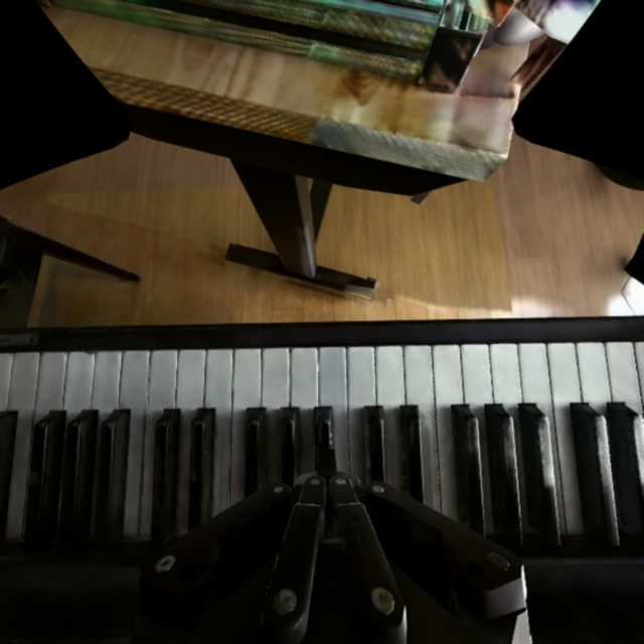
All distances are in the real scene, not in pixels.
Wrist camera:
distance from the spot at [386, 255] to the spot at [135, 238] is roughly 1.199 m
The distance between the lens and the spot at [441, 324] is 0.198 m.
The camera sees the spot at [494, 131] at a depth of 0.207 m.
